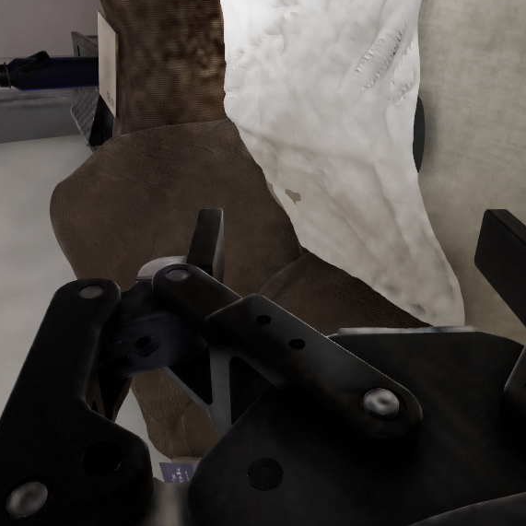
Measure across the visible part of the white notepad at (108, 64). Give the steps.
Real size ≈ 19.1 cm
Edge pixels: (107, 19), (109, 108)
Apparent size = √((109 - 107)² + (108 - 19)²) = 89 px
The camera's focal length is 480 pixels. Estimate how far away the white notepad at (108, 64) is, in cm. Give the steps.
Depth = focal length × real size / apparent size = 480 × 19.1 / 89 = 103.0 cm
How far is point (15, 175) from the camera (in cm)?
167.1
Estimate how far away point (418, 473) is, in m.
0.07
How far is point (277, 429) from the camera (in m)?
0.08
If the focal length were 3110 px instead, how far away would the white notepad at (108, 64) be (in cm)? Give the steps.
Depth = focal length × real size / apparent size = 3110 × 19.1 / 89 = 667.4 cm
